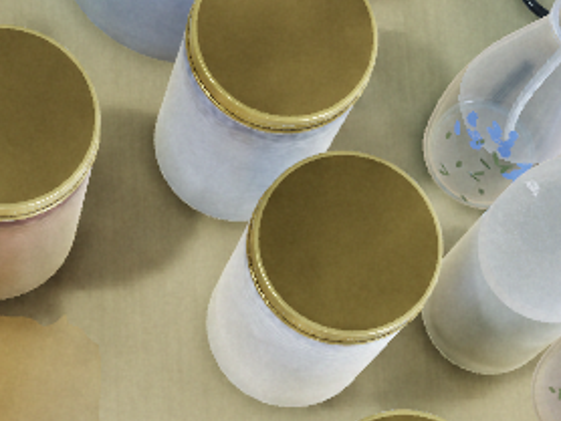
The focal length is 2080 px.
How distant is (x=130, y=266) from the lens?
1.11 m

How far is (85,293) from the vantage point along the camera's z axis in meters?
1.10

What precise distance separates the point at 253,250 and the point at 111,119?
0.21 meters

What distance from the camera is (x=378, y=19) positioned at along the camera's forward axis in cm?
116.9

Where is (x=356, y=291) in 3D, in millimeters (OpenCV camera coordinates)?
(34, 37, 941)

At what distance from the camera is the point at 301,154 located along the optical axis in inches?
40.02

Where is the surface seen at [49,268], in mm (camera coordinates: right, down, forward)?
(-118, 30, 1070)

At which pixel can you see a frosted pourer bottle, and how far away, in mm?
(549,272), 947 mm

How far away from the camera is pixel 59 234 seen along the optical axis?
1013 millimetres

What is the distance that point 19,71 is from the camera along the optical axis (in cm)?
94.5

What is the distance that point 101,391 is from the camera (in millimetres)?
1085

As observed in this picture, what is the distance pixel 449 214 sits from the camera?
1.14 metres
